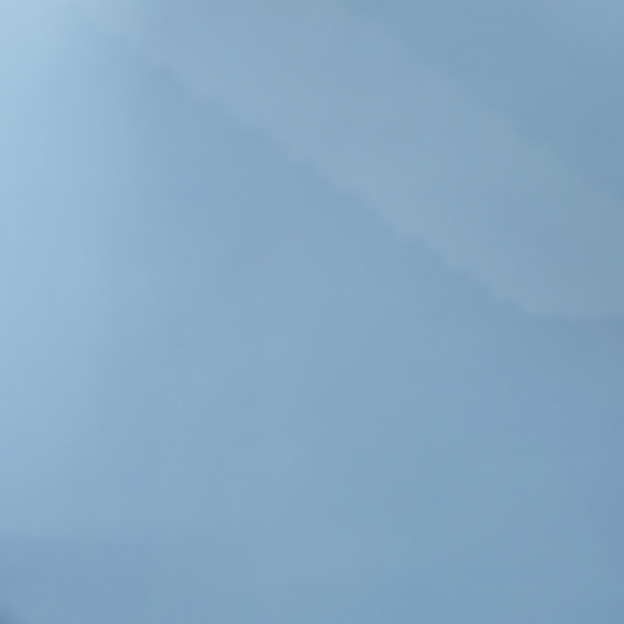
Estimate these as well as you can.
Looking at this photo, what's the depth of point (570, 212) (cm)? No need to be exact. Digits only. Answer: 9
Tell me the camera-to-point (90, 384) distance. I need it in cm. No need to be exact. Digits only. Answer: 9
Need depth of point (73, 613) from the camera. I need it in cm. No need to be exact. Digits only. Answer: 10
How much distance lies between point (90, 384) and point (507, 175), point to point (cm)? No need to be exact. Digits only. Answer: 3
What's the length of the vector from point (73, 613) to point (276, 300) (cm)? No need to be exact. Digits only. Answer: 3
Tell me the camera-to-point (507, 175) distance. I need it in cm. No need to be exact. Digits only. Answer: 9
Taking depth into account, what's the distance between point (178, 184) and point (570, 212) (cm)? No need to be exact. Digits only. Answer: 3
